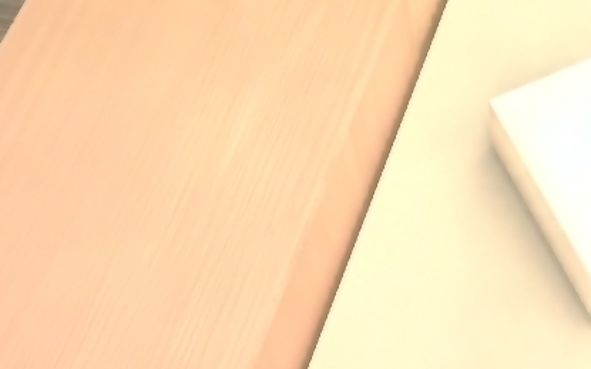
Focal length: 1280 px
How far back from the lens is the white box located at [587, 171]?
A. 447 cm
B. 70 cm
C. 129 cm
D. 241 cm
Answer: C.
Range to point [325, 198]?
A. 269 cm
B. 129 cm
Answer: B.
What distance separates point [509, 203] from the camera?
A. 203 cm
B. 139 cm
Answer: B.
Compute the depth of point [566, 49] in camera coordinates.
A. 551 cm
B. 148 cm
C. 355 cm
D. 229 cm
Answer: B.
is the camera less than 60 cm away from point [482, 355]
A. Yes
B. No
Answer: B.
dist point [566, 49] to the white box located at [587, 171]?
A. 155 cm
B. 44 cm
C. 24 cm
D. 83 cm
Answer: C.
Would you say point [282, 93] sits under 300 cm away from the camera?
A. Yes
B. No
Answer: A.
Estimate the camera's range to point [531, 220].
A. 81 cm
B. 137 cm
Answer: B.
